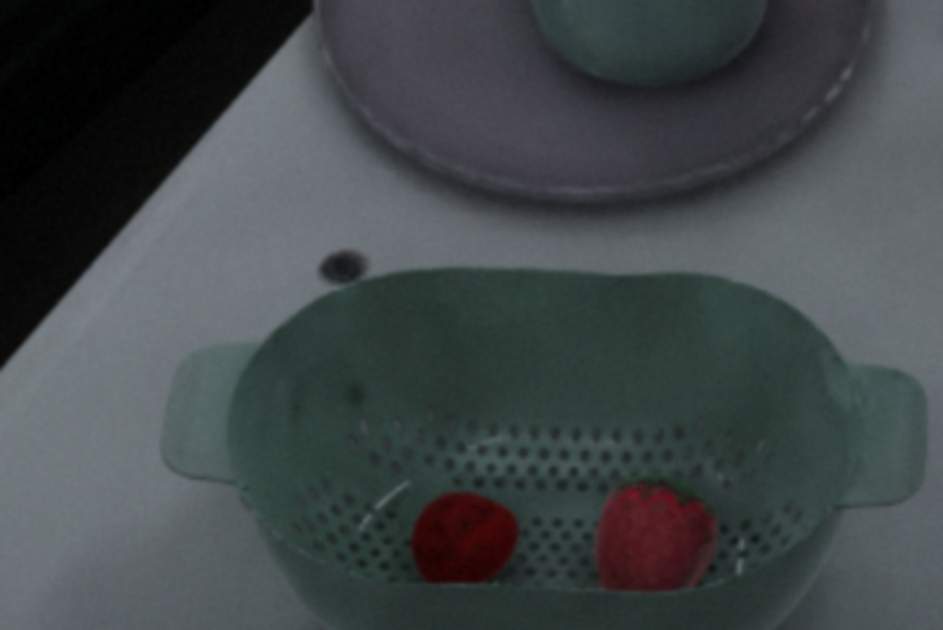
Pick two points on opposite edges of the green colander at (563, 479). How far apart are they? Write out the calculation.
True span ≈ 30.3 cm
Opposite edges: (168, 467), (916, 490)
Apparent span = √((916 − 168)² + (490 − 467)²) = 748 px
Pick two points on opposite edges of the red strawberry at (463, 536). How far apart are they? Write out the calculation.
True span ≈ 4.5 cm
Opposite edges: (411, 536), (518, 536)
Apparent span = 518 − 411 = 107 px
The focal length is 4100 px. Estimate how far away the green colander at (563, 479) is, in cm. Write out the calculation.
Depth = focal length × true span / apparent span = 4100 × 30.3 / 748 = 166.1 cm
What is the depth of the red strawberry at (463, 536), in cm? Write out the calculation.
Depth = focal length × true span / apparent span = 4100 × 4.5 / 107 = 172.4 cm
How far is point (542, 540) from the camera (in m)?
1.76
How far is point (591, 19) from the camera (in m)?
1.92
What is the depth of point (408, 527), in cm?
176.6
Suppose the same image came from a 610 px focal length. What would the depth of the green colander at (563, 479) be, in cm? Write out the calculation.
Depth = focal length × true span / apparent span = 610 × 30.3 / 748 = 24.7 cm
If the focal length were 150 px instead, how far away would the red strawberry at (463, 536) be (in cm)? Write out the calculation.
Depth = focal length × true span / apparent span = 150 × 4.5 / 107 = 6.3 cm
